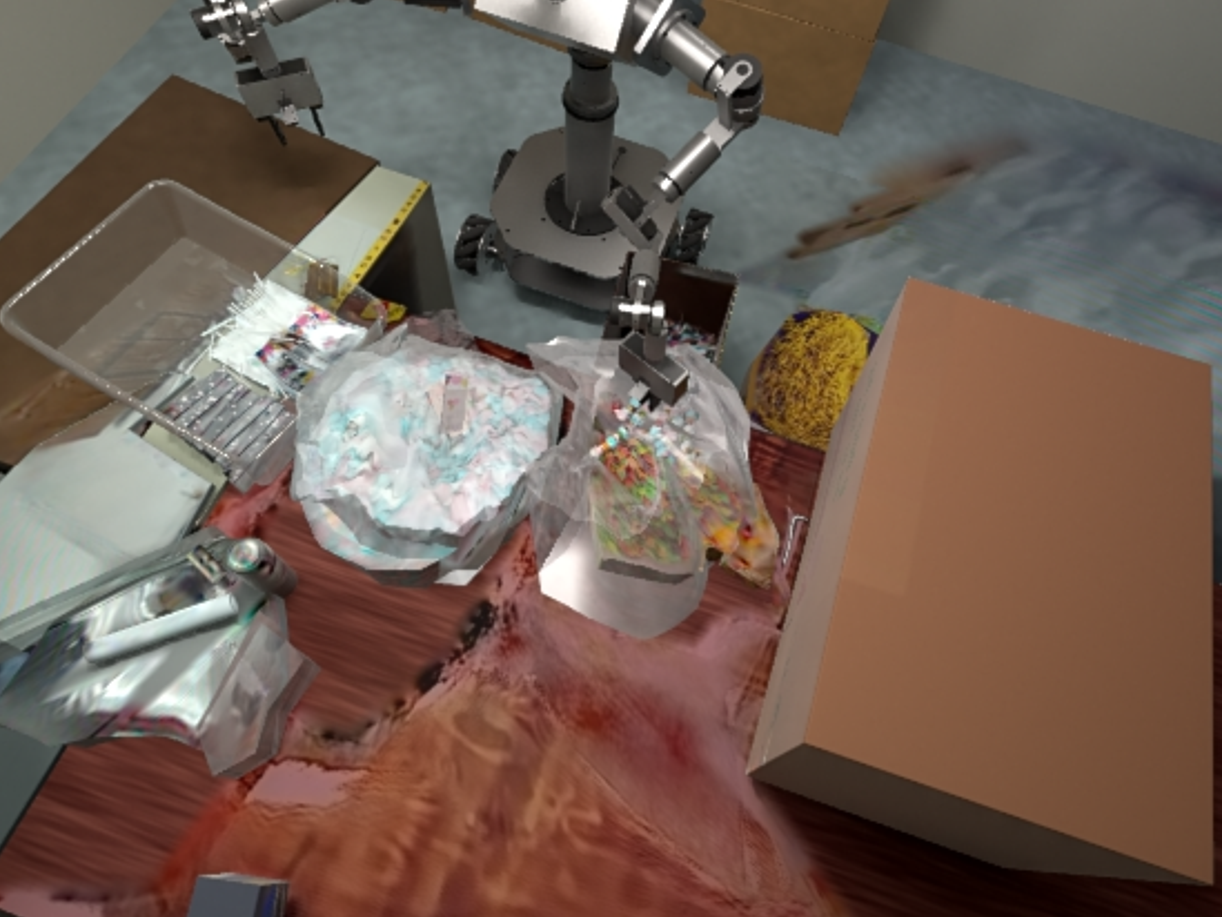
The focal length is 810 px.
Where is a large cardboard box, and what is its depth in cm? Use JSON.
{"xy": [973, 693], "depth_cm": 100.2}
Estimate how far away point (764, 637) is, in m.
1.57
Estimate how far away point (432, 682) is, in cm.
146.7
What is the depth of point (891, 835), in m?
1.43
